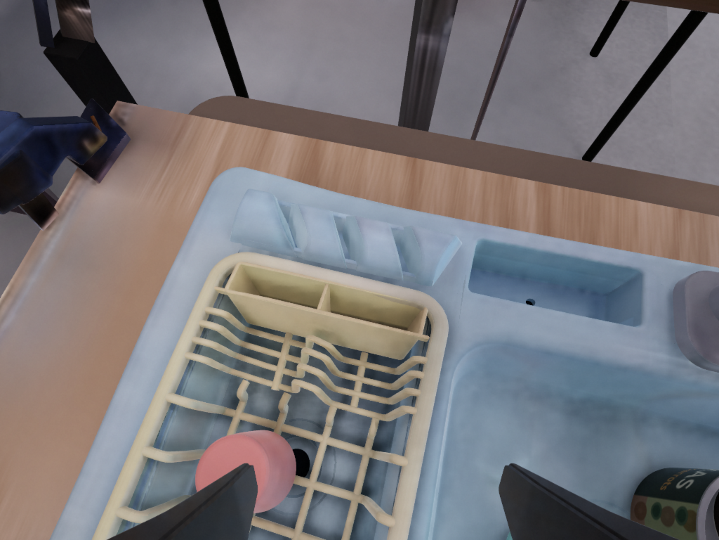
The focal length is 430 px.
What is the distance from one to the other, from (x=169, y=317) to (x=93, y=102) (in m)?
0.274

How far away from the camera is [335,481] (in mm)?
249

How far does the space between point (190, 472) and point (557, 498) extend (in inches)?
8.54

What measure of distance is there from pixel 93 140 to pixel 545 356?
0.365 meters

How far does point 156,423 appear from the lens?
203mm

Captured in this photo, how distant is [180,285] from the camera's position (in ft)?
0.785

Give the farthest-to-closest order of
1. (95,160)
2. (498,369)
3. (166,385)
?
(95,160) → (498,369) → (166,385)

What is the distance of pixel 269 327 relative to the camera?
10.29 inches

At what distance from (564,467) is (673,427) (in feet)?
0.237

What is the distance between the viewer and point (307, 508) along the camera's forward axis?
0.237m

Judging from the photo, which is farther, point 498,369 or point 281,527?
point 498,369

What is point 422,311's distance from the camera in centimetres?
22.9

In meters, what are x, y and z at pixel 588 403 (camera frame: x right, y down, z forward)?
(0.139, 0.081, 0.261)

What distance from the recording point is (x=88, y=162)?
0.363 metres

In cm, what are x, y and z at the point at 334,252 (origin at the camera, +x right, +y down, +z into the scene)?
(-1.3, -1.0, 23.2)

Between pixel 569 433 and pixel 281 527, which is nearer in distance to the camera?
pixel 281 527

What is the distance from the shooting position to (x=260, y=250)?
0.812 feet
